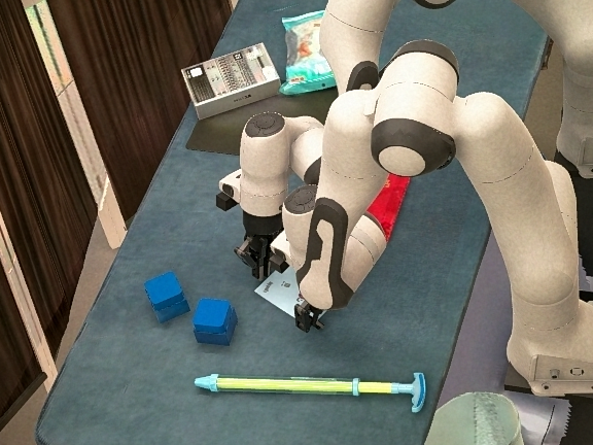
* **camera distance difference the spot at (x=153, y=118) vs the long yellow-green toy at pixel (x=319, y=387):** 1.01 meters
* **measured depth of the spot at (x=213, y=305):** 2.63 meters
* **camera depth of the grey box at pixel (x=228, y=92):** 3.00 meters
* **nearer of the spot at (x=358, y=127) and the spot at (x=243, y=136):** the spot at (x=358, y=127)
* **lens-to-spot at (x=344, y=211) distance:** 2.20 meters
